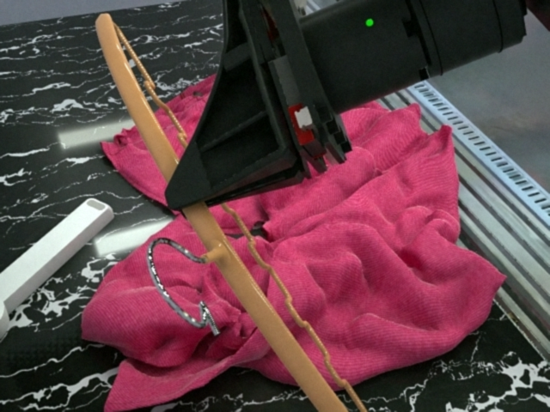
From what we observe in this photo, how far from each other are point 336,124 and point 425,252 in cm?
36.7

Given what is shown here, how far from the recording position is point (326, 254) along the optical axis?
0.668m

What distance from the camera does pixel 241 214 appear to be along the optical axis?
2.443 ft

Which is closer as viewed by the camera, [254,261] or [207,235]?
[207,235]

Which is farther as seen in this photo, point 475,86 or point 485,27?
point 475,86

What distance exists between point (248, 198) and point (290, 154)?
1.413 ft

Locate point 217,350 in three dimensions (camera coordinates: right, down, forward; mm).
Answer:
(-53, 135, 610)

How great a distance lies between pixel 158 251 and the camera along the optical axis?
0.697 m

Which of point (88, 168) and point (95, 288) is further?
point (88, 168)

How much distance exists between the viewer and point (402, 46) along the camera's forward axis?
1.075 ft

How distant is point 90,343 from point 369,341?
10.48 inches

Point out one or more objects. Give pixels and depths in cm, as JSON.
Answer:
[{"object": "orange hanger", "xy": [315, 390], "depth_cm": 35.6}]

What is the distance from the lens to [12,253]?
703mm

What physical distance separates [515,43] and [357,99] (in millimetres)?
86

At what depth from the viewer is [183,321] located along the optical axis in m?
0.592

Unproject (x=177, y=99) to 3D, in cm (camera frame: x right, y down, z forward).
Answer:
(-13.8, -15.1, 92.3)

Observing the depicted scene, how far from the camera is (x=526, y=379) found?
0.627 metres

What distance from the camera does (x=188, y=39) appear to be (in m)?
1.065
